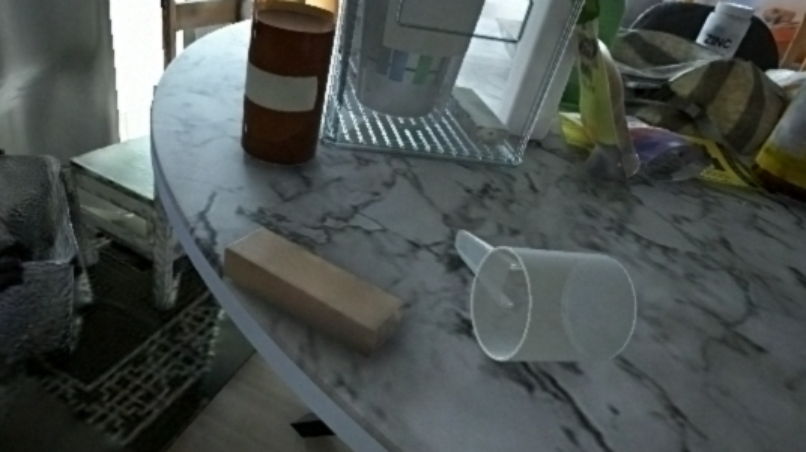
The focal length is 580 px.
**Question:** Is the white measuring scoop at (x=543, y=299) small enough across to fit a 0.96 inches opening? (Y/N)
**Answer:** N.

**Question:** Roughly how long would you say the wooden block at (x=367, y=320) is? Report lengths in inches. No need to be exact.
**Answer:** 3 inches.

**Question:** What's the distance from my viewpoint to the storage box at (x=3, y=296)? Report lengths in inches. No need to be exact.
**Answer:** 39 inches.

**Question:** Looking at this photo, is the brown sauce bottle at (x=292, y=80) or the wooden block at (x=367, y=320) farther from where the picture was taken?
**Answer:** The brown sauce bottle.

